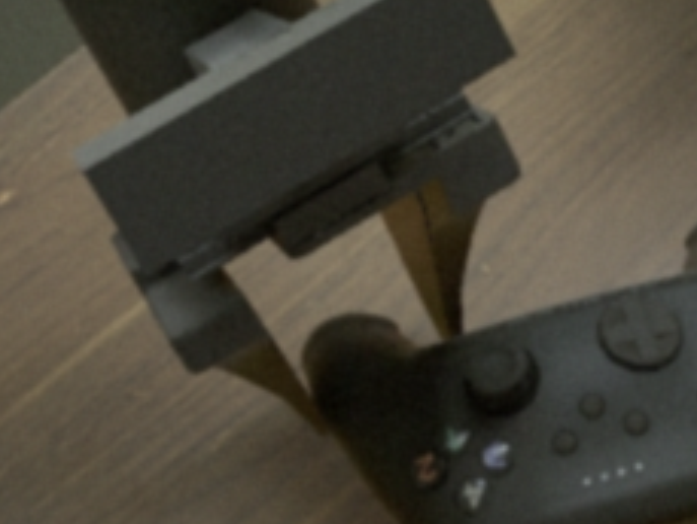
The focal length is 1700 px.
Estimate depth: the black controller at x=689, y=373.
A: 158 centimetres B: 48 centimetres C: 26 centimetres D: 87 centimetres
Answer:
B
What's the distance between the surface at x=53, y=263 and the black controller at x=689, y=373?
A: 43 centimetres B: 71 centimetres C: 117 centimetres D: 26 centimetres
Answer:
D
Estimate depth: the surface at x=394, y=476.
A: 48 centimetres B: 22 centimetres
Answer:
A
Work out how far the surface at x=619, y=129 is from the camera's viewpoint.
A: 39 centimetres B: 61 centimetres
Answer:
B
Who is nearer to the camera, the surface at x=652, y=71 or the surface at x=518, y=382?
A: the surface at x=652, y=71 B: the surface at x=518, y=382
Answer:
B
Please estimate how far the surface at x=415, y=309 lies from the surface at x=518, y=382.
A: 4 centimetres B: 9 centimetres C: 6 centimetres D: 12 centimetres
Answer:
D
How far away from the viewer does the surface at x=433, y=391 sit?
A: 49 centimetres B: 303 centimetres C: 90 centimetres D: 165 centimetres
Answer:
A
What's the distance to the surface at x=415, y=309 from the camera position?
A: 15 centimetres B: 118 centimetres C: 59 centimetres D: 30 centimetres
Answer:
C
